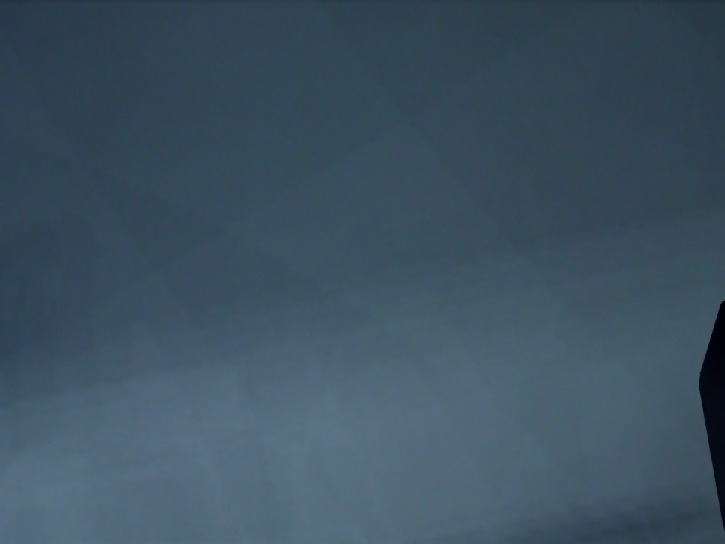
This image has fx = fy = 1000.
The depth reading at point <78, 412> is 37 centimeters.
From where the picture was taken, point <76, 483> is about 36 centimeters away.
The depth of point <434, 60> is 36 centimeters.
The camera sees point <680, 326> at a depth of 33 centimeters.
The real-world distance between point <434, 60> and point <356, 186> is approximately 5 centimeters.
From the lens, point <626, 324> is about 34 centimeters away.
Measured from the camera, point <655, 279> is 34 centimeters away.
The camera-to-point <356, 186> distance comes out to 36 centimeters.
